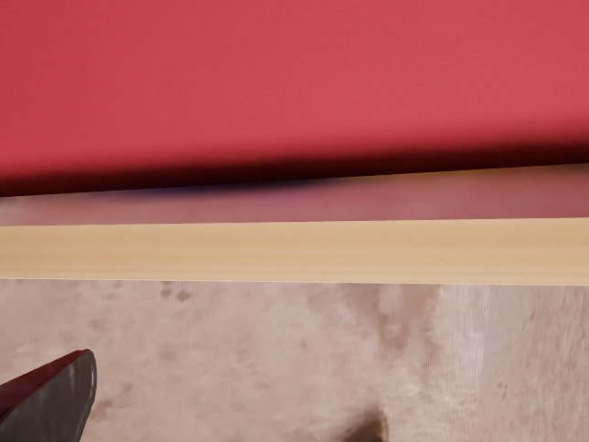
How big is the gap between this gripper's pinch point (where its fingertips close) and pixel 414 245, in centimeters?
21.7

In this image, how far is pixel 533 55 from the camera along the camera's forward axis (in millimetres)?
319

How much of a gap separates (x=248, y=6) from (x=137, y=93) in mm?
75

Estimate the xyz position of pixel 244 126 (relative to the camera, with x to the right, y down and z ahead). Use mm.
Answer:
(-23, -44, 379)

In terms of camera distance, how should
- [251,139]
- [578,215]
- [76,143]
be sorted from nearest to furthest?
[578,215]
[251,139]
[76,143]

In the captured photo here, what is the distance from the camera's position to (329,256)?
0.361 metres

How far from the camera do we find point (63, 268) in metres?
0.421

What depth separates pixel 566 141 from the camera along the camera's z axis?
1.103 ft

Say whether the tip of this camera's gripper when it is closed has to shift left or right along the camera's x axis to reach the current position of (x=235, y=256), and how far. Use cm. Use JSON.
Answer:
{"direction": "left", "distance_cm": 4.2}

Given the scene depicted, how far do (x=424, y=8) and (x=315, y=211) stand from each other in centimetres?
9.8

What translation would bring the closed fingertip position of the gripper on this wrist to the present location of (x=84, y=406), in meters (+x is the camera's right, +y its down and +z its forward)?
(-0.044, 0.008, -0.013)

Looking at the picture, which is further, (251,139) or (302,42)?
(251,139)

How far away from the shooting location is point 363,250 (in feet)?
1.161

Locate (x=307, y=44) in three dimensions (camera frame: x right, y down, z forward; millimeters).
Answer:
(6, -74, 345)

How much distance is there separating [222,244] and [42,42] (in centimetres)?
12.6

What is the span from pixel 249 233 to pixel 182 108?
68 millimetres

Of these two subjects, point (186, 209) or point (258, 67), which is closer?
point (258, 67)

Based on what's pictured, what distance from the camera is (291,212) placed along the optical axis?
366 millimetres

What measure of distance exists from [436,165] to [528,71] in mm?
59

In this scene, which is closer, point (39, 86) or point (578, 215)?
point (578, 215)

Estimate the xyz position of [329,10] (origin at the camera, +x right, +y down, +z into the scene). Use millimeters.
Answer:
(14, -85, 333)

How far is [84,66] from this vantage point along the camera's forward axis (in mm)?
385

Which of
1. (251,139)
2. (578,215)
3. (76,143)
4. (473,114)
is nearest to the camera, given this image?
(578,215)

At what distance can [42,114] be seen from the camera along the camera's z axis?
0.410 metres

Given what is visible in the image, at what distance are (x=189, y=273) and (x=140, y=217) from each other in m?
0.036

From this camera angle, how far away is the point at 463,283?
0.345m
